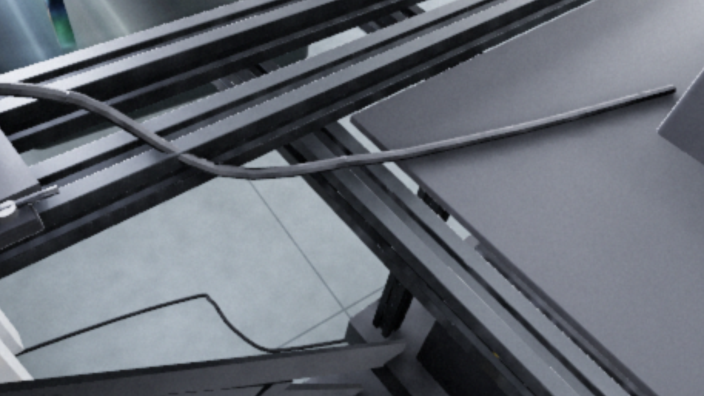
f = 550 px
In terms of distance to the camera, between the surface at column 629, row 87 and the surface at column 395, row 151 the larger belongs to the surface at column 629, row 87.
In terms of distance to the camera, between the cable at column 498, row 134 and the surface at column 441, row 305 the larger belongs to the cable at column 498, row 134.
In terms of distance to the camera, between the surface at column 102, row 165 and the surface at column 641, row 2 the larger belongs to the surface at column 641, row 2.
